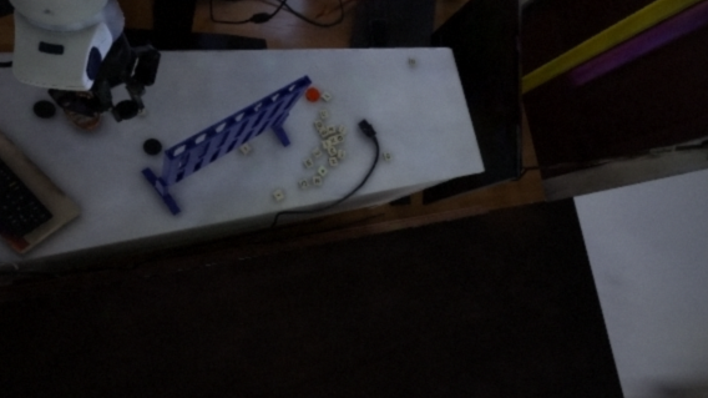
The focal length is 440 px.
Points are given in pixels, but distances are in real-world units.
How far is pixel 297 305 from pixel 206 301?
0.298 m

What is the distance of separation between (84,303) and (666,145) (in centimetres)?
202.4

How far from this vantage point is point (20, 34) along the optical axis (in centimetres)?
42.7

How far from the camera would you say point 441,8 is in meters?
2.067

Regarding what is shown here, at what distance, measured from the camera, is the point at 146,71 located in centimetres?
61.7

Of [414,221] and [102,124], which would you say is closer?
[102,124]

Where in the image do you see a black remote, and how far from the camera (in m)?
(5,197), 0.695 m

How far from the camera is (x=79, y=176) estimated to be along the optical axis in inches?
31.00

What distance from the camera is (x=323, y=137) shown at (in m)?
0.996

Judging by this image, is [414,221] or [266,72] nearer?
[266,72]

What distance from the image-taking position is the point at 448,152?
3.727ft

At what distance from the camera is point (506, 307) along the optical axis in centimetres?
190.3

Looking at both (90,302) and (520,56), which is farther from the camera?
(520,56)

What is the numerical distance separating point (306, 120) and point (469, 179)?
0.738 metres

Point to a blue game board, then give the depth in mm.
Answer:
(226, 140), 727 mm

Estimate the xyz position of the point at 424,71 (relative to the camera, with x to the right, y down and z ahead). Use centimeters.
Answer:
(18.8, -33.8, 115.3)

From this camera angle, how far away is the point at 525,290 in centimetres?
196.5

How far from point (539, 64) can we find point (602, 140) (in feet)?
1.605

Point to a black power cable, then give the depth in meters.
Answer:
[365, 130], 1.024 meters

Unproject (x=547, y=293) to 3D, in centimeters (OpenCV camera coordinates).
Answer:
(90.5, 44.1, 201.7)
